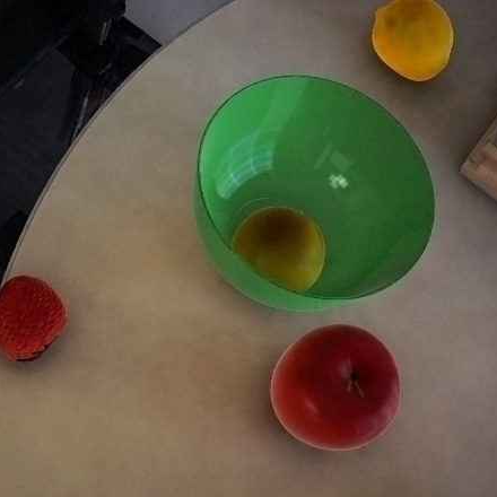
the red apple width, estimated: 3.0 inches
